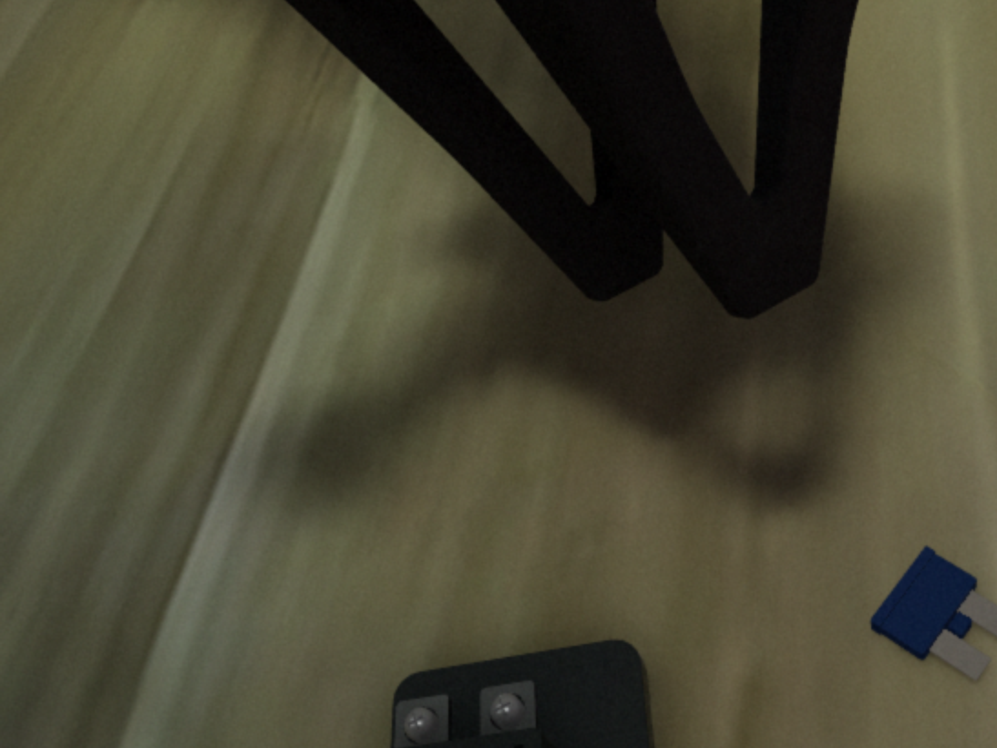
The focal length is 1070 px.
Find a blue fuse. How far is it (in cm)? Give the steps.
Pixel: (930, 590)
Opposite edges: (917, 658), (974, 576)
Span in pixels = √((974 − 917)² + (658 − 576)²) = 100 px
Real span ≈ 1.8 cm
Depth = focal length × real span / span in pixels = 1070 × 1.8 / 100 = 19.3 cm
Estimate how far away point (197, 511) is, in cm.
24.9
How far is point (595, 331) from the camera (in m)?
0.249
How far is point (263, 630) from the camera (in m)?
0.225
